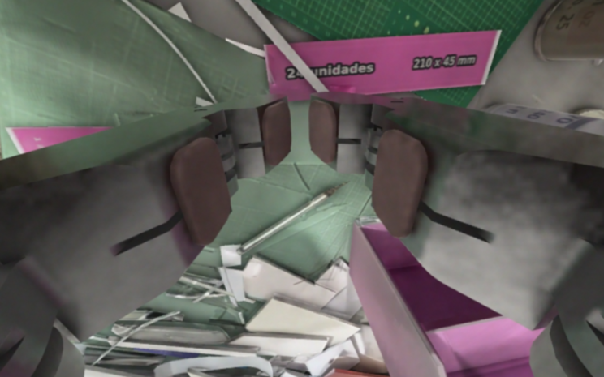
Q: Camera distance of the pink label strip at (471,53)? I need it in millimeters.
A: The depth of the pink label strip at (471,53) is 206 mm.
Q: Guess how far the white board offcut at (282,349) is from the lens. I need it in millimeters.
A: The camera sees the white board offcut at (282,349) at a depth of 369 mm.
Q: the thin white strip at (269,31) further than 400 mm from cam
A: no
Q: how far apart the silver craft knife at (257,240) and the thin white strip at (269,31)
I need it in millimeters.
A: Measured point to point, the silver craft knife at (257,240) and the thin white strip at (269,31) are 208 mm apart.
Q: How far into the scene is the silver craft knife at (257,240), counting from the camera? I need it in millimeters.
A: The camera is separated from the silver craft knife at (257,240) by 265 mm.
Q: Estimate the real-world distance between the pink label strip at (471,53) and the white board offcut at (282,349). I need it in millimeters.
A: Measured in 3D, the distance from the pink label strip at (471,53) to the white board offcut at (282,349) is 464 mm.
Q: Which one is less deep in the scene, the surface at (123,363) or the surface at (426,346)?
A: Checking the surface at (123,363) against the surface at (426,346), the one with less depth is the surface at (426,346).
